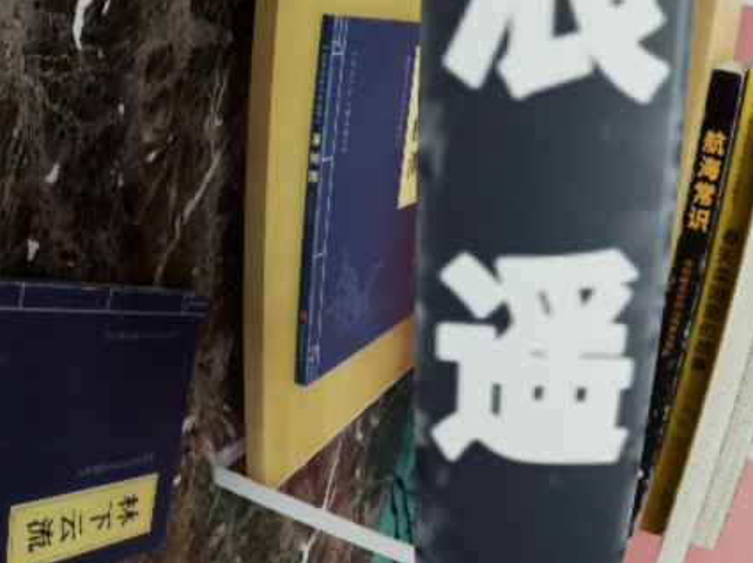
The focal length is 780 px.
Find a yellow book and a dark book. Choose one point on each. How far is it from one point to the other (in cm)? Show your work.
Yellow book: pixel (721, 252), depth ~ 29.1 cm
Dark book: pixel (597, 105), depth ~ 3.1 cm
Gap across the image ~ 9.1 cm
Depth gap = 29.1 - 3.1 = 26.0 cm
Straight-line distance = sqrt(gap across the image**2 + depth gap**2) = sqrt(9.1**2 + 26.0**2) = 27.5 cm
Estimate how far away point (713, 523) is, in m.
0.334
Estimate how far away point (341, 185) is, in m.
0.371
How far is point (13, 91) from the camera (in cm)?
22.4
